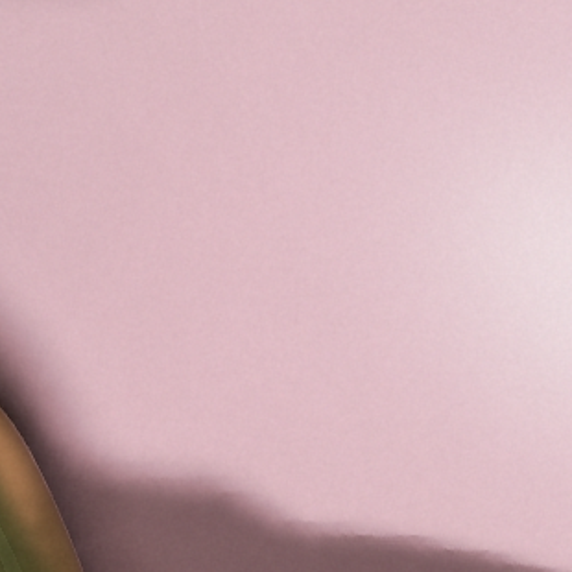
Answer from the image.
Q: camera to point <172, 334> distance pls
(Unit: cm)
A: 8.1 centimeters.
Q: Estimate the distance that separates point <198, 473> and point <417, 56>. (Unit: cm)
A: 5.4 centimeters.
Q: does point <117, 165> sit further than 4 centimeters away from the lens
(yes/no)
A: Yes.
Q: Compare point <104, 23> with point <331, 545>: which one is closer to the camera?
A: Point <104, 23>.
